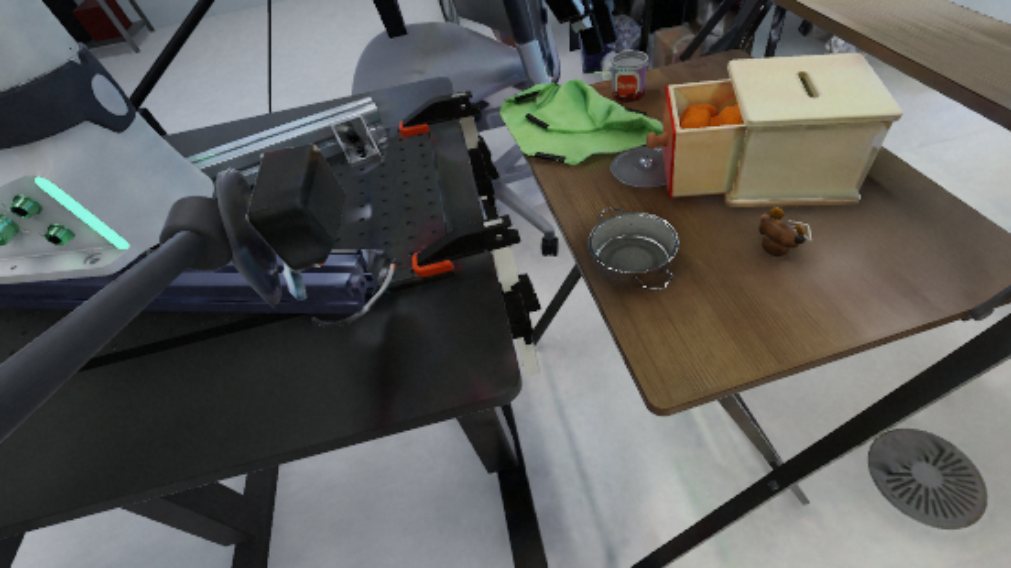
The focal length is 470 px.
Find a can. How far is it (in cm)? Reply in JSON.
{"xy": [632, 87], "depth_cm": 74.4}
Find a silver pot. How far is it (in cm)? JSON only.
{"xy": [645, 246], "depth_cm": 54.9}
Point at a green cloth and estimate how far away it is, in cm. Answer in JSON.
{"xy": [612, 127], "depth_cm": 69.6}
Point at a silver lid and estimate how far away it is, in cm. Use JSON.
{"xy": [632, 162], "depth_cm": 65.0}
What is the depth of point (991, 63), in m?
0.480
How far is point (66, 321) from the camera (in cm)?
16.4
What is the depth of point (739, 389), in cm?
43.0
